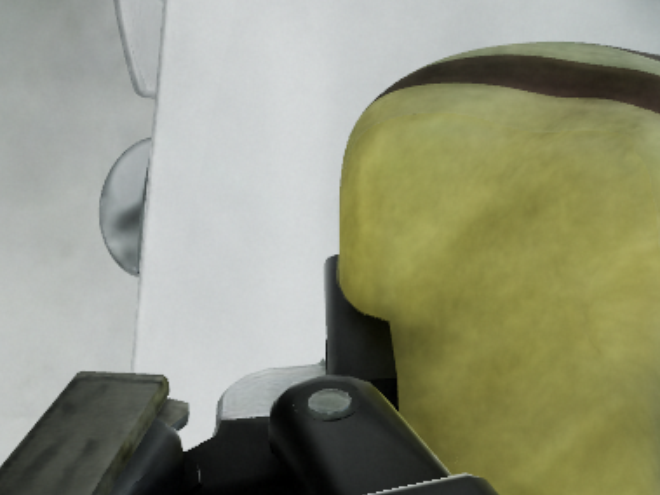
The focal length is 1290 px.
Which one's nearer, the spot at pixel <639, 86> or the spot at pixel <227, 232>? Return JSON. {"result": "spot at pixel <639, 86>"}
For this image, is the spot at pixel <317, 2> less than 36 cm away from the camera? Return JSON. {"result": true}
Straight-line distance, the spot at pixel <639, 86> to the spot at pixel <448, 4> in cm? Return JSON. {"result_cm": 9.1}
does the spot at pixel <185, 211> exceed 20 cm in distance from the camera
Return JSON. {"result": true}
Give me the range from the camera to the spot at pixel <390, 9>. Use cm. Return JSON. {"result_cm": 22.7}
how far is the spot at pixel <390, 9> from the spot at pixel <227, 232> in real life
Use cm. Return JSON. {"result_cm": 5.2}
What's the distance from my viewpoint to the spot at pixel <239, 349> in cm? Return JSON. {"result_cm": 25.2}
